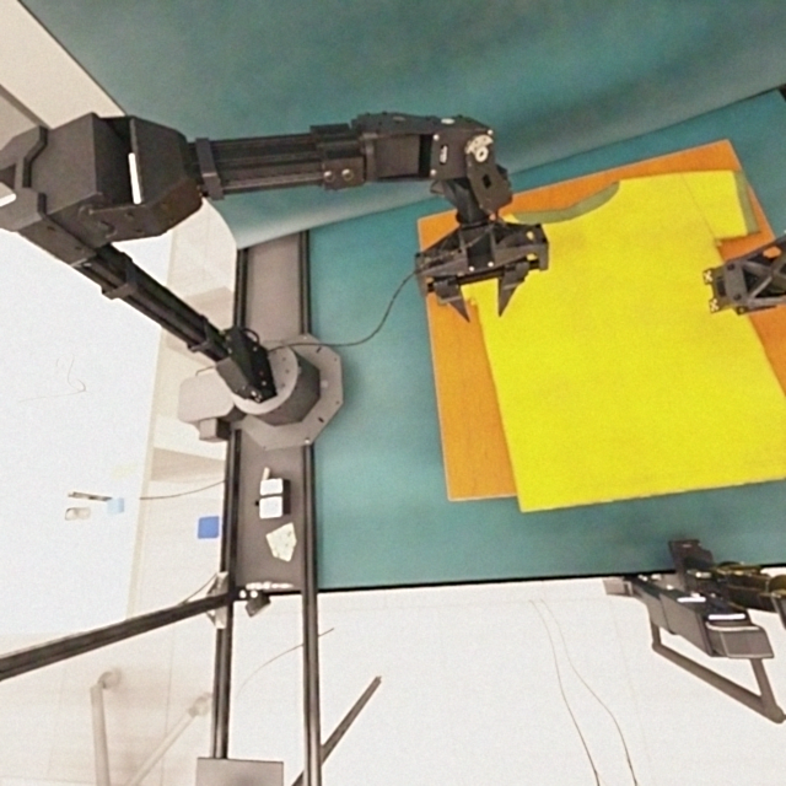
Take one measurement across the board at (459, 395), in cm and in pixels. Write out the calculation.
True span ≈ 7.7 cm
Edge pixels: (438, 398), (495, 391)
Span in the image = √((495 − 438)² + (398 − 391)²) = 57 px
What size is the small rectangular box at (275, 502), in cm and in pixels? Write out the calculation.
True span ≈ 6.1 cm
Edge pixels: (275, 478), (275, 517)
Span in the image = 517 − 478 = 39 px
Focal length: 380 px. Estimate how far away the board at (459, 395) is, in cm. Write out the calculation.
Depth = focal length × true span / span in the image = 380 × 7.7 / 57 = 51.3 cm
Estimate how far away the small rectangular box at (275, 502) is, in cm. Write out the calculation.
Depth = focal length × true span / span in the image = 380 × 6.1 / 39 = 59.4 cm
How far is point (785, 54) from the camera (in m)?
0.59
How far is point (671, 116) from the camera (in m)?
0.66
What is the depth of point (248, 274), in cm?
83.5
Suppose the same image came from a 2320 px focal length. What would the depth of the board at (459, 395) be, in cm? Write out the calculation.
Depth = focal length × true span / span in the image = 2320 × 7.7 / 57 = 313.4 cm
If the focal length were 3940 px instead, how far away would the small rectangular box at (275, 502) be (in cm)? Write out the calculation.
Depth = focal length × true span / span in the image = 3940 × 6.1 / 39 = 616.3 cm
